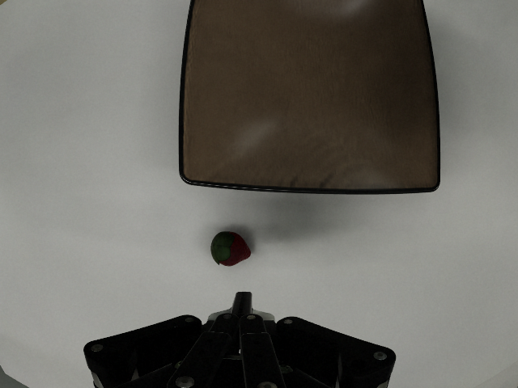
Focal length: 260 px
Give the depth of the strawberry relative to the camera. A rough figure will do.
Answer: Maybe 8 inches.
